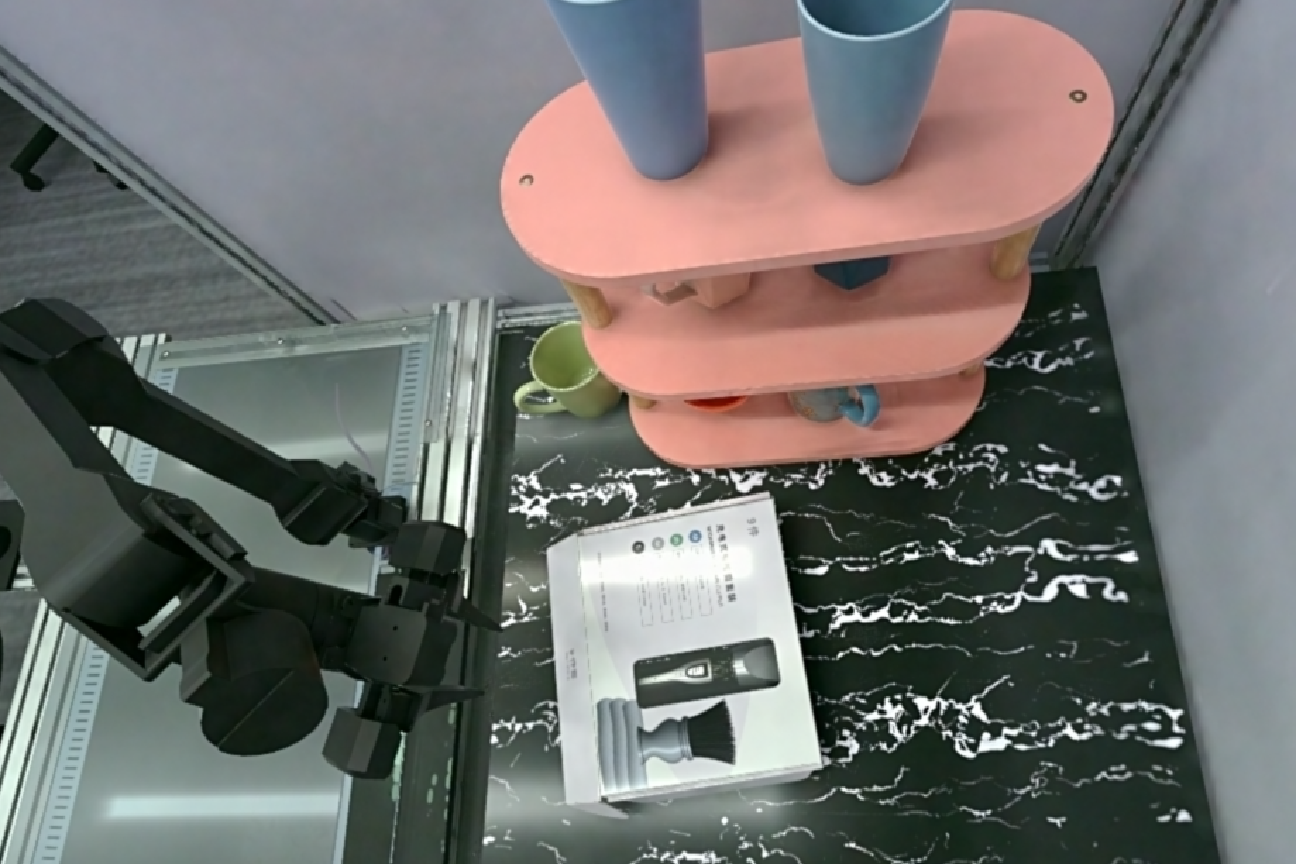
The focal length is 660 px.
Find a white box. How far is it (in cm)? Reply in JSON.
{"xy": [673, 723], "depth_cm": 63.9}
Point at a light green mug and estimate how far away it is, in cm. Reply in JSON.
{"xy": [552, 358], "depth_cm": 78.8}
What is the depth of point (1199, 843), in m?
0.60
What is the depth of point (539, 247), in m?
0.45
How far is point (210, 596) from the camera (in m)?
0.37
